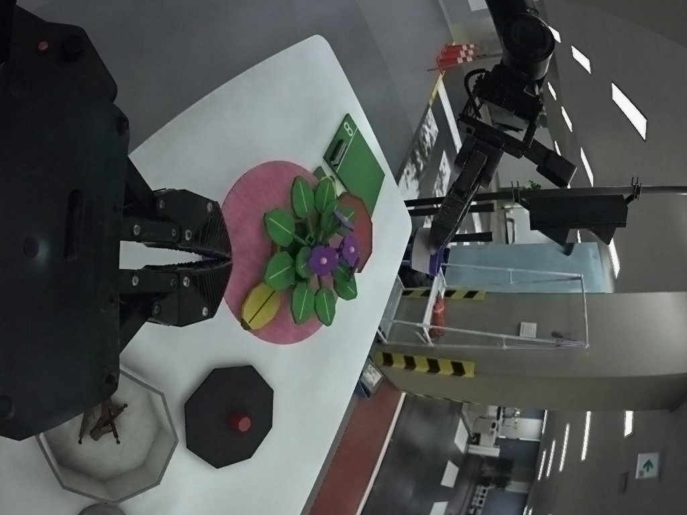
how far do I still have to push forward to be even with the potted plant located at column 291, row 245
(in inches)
Around 4.4 inches forward.
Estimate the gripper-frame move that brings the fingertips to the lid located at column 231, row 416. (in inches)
The gripper should go 3.2 inches to the left, 8.2 inches down and 6.4 inches forward.
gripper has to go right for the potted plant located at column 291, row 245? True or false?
true
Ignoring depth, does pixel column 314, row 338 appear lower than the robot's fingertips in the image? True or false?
True.
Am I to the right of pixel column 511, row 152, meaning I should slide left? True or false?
false
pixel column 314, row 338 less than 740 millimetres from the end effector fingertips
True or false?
true
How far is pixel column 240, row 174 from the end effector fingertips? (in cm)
Looks like 24.9 centimetres.
